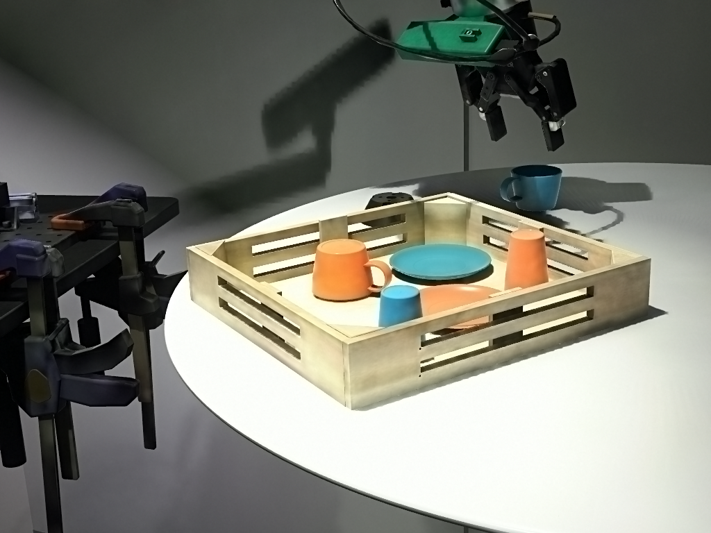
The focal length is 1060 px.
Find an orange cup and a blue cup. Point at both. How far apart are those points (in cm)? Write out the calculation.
Orange cup: pixel (335, 280), depth ≈ 95.5 cm
Blue cup: pixel (539, 188), depth ≈ 119.9 cm
Difference across the image ≈ 24.8 cm
Depth difference = 119.9 - 95.5 = 24.4 cm
Distance = √(difference across the image² + depth difference²) = √(24.8² + 24.4²) = 34.8 cm
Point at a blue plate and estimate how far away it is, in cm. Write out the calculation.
Pixel: (454, 261)
Opposite edges: (388, 261), (490, 261)
Size in the image = 490 - 388 = 102 px
Physical size ≈ 9.9 cm
Distance from the camera = focal length · physical size / size in the image = 1060 · 9.9 / 102 = 102.9 cm
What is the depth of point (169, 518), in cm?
234.5
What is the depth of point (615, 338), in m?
0.86
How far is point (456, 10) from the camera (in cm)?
110.7
